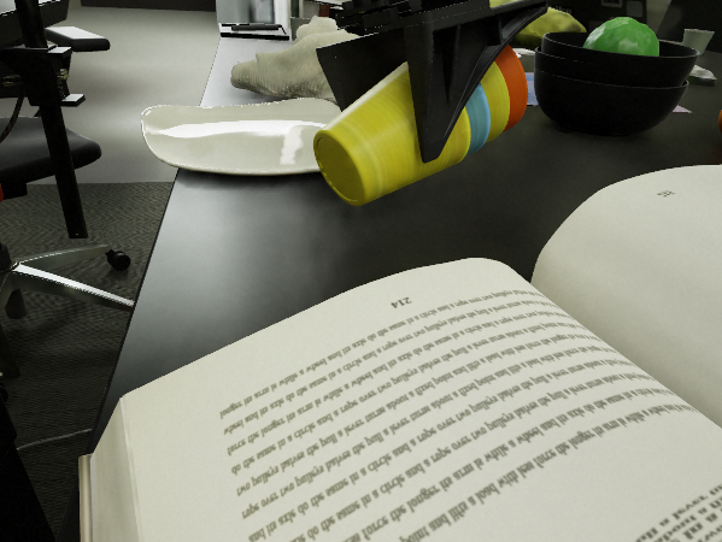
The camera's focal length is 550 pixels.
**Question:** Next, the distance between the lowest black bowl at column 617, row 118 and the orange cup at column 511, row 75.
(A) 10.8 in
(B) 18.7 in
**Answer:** A

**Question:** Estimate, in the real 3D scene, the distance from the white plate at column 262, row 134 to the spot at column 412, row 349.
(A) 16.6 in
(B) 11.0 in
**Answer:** A

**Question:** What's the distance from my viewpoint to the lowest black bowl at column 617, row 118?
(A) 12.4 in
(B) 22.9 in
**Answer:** B

